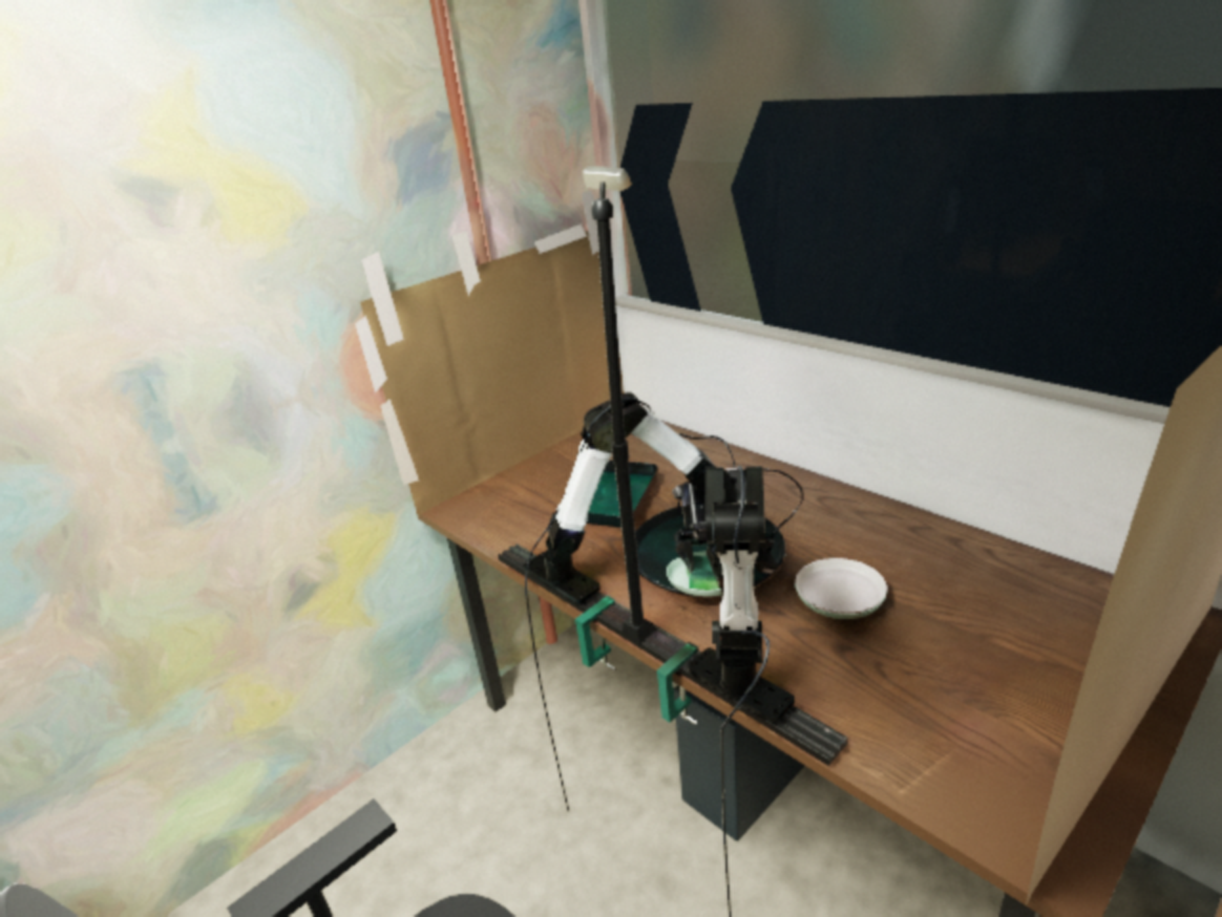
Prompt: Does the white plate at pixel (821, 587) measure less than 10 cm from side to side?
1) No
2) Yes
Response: 1

